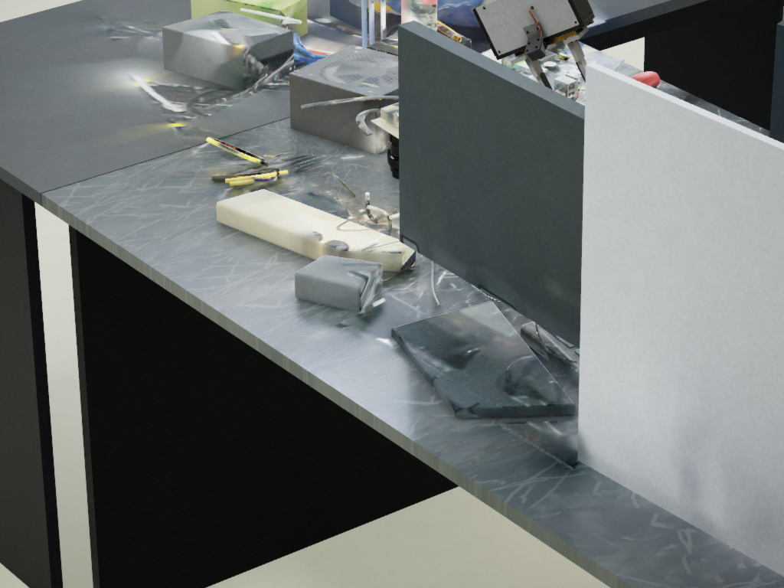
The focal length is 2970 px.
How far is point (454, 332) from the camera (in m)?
3.720
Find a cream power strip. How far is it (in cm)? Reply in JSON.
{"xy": [252, 213], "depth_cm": 398.8}
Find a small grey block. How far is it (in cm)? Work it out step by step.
Pixel: (334, 282)
Edge pixels: (294, 276), (381, 289)
Size in the image = sqrt((381 - 294)**2 + (289 - 276)**2) = 88 px
True size ~ 11.5 cm
Depth = focal length * true size / size in the image = 2970 * 11.5 / 88 = 388.1 cm
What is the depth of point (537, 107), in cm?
346.8
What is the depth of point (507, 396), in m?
3.571
